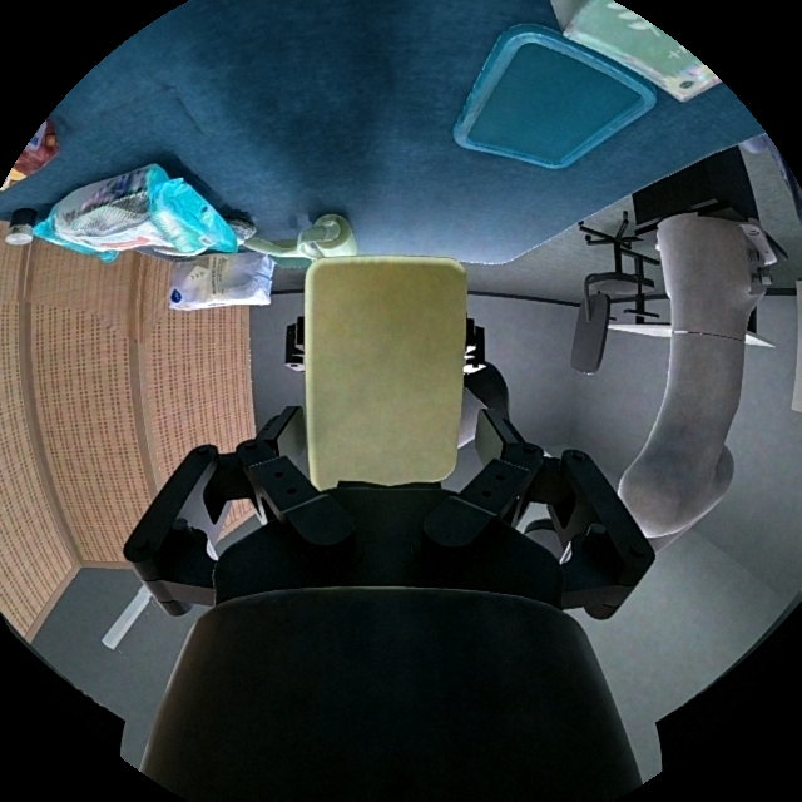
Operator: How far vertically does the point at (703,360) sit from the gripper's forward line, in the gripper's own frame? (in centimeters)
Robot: The TCP, moving up or down in the tool frame to center on the point at (703,360), needs to go 2.4cm up.
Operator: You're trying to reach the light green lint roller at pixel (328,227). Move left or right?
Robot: The side of the gripper that the light green lint roller at pixel (328,227) is on is the left.
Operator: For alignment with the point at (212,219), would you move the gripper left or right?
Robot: To reach the point at (212,219), the hand has to go left.
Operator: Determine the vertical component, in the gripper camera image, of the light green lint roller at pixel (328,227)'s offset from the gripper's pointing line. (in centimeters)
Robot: To line the gripper up with the light green lint roller at pixel (328,227) in its own frame, it must move 14.6cm up.
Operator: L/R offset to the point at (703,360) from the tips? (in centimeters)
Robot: For the fingers to line up with the point at (703,360), the hand should shift 34.6cm to the right.
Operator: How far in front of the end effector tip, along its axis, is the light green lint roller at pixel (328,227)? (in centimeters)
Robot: Depth-wise, along the approach, the light green lint roller at pixel (328,227) lies in front of the fingers by 28.3cm.
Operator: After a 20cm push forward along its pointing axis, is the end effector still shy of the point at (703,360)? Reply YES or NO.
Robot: NO
